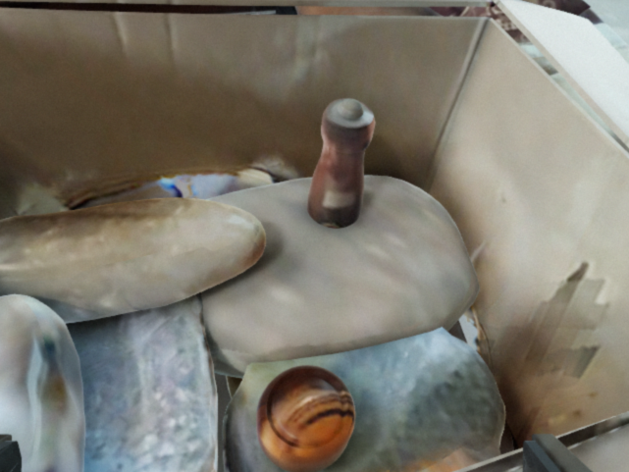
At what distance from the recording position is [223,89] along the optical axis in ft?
1.28

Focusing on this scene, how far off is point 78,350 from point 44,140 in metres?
0.16

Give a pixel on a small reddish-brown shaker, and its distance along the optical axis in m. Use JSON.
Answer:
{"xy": [329, 200], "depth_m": 0.419}

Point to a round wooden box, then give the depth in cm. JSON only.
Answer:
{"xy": [313, 415], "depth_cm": 32.9}

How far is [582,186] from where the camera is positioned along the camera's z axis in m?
0.33

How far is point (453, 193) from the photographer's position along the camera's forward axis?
507 mm

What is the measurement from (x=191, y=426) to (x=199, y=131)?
8.88 inches

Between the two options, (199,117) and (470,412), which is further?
(199,117)

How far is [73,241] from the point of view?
33.1 centimetres

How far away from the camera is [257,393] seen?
1.237 feet

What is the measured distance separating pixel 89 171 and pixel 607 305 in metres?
0.41

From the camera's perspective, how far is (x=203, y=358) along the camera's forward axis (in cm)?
36.5

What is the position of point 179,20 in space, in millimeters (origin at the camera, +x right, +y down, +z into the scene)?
(-86, -140, 337)

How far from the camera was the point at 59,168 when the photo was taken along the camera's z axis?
417 mm

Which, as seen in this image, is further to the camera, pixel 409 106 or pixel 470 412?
pixel 409 106

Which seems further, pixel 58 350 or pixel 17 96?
pixel 17 96

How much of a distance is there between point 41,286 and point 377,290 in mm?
235

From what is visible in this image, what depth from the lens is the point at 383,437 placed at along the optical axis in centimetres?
36.0

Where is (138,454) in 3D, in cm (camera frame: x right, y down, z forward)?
(-10.7, 13.5, 31.9)
